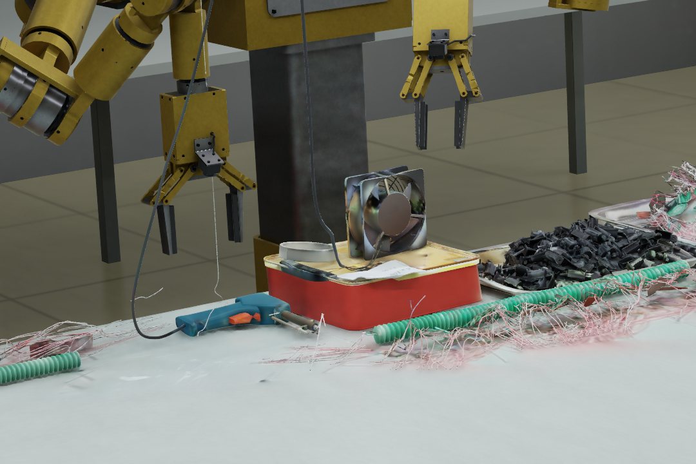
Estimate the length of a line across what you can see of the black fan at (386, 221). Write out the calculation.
Actual size ~ 12.5 cm
Opposite edges: (383, 170), (388, 255)
Size in the image = sqrt((388 - 383)**2 + (255 - 170)**2) = 85 px
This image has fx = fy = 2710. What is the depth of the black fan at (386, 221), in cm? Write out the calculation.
Depth = focal length * actual size / size in the image = 2710 * 12.5 / 85 = 398.5 cm
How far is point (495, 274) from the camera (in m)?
3.986
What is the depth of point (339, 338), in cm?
375.4
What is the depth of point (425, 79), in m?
3.961
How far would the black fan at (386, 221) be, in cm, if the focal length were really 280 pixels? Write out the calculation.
Depth = focal length * actual size / size in the image = 280 * 12.5 / 85 = 41.2 cm
